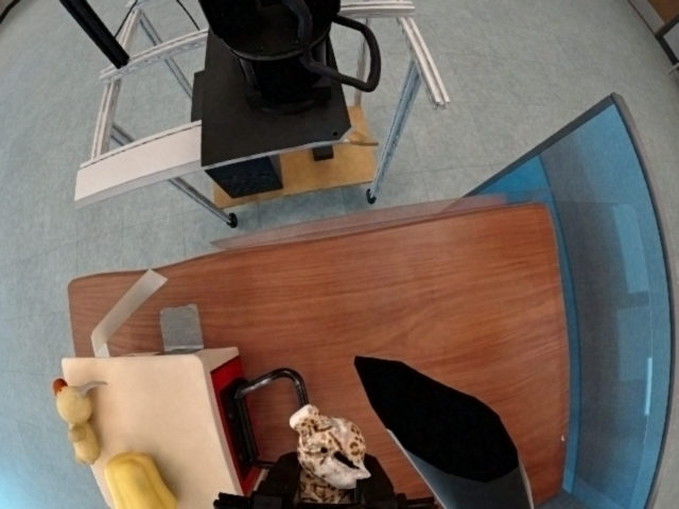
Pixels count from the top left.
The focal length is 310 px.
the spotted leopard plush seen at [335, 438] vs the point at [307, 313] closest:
spotted leopard plush seen at [335, 438]
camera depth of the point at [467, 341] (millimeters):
281
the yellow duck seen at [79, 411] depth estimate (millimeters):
146
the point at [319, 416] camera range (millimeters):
132
